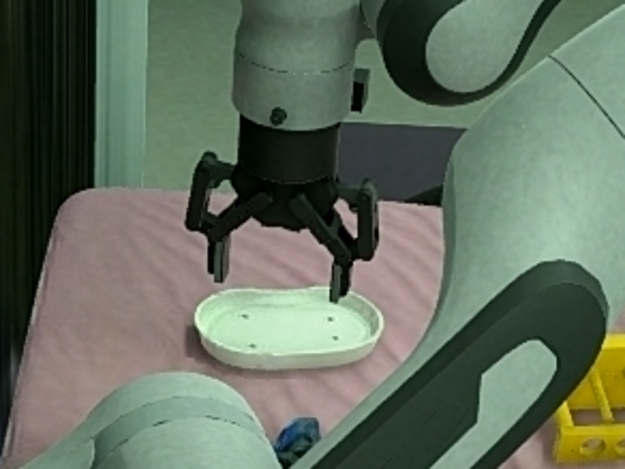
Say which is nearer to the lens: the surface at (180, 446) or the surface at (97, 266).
surface at (180, 446)

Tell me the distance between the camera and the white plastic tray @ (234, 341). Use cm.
167

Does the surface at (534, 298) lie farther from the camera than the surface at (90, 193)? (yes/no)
No

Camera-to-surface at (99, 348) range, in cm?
166

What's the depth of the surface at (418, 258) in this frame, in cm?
183

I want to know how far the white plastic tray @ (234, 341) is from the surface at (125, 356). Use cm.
10

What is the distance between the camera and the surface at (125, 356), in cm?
165

